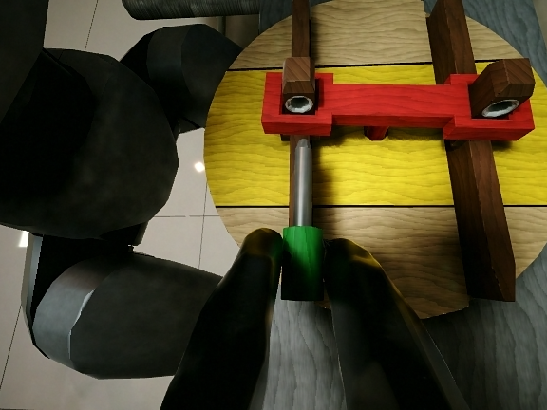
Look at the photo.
Q: Is the peg @ (300, 270) farther from the camera than pixel (514, 239), or is it the other way around?
A: pixel (514, 239)
Q: Can you tell me which is farther away, pixel (385, 278) or the batten @ (487, 237)?
A: batten @ (487, 237)
Q: Check which of pixel (470, 7) and the red wooden bar @ (375, 115) is farther from the camera.
A: pixel (470, 7)
Q: Pixel (4, 293) vs pixel (539, 334), which is nearer the lens?
A: pixel (539, 334)
Q: Find the distance between pixel (445, 36) and the camera. In centimetres, please. Leave out the unit.
A: 14.2
Q: Guess how far pixel (539, 371) is from the lens. In centimetres, please. Leave out the unit.
A: 11.7
